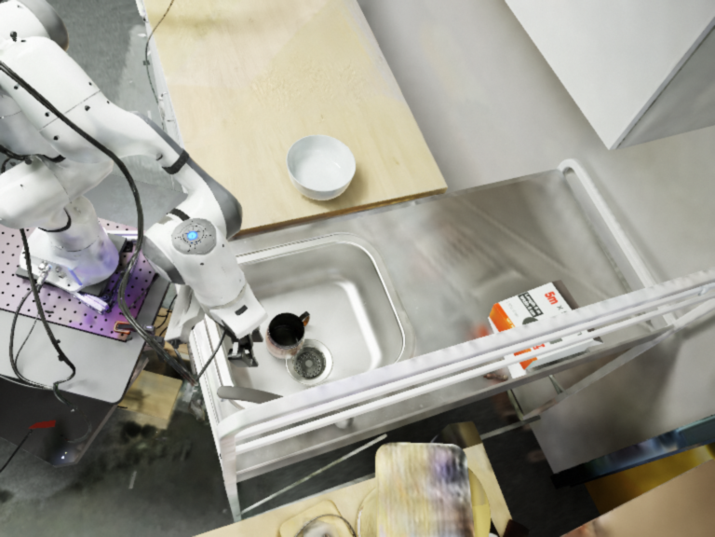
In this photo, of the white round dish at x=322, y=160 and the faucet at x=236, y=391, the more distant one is the white round dish.
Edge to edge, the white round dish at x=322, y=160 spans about 0.17 m.
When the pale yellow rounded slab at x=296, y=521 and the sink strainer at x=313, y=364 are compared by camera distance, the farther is the sink strainer.
